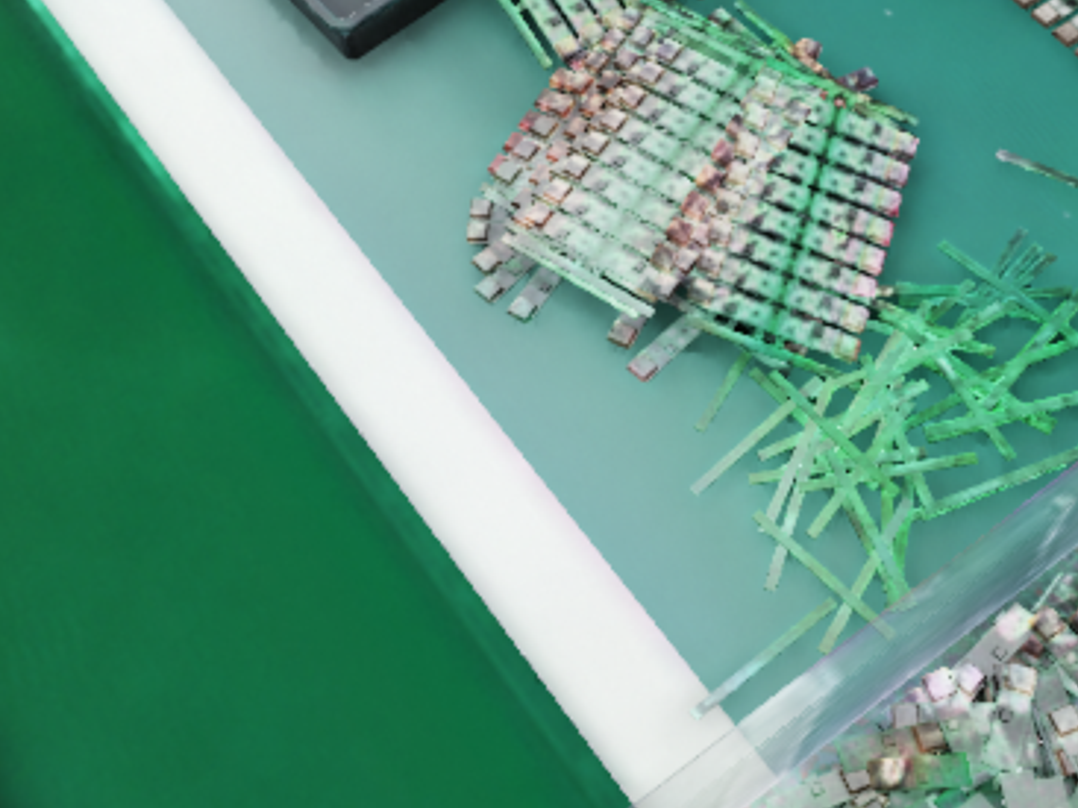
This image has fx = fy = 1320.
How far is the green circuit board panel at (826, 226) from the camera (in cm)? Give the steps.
True size ~ 6.6 cm
Endpoints: (720, 192), (889, 246)
Size in the image = sqrt((889 - 720)**2 + (246 - 192)**2) = 177 px
Depth = focal length * true size / size in the image = 1320 * 6.6 / 177 = 49.2 cm
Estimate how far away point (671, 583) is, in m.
0.448
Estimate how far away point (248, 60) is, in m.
0.545
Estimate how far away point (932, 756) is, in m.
0.401
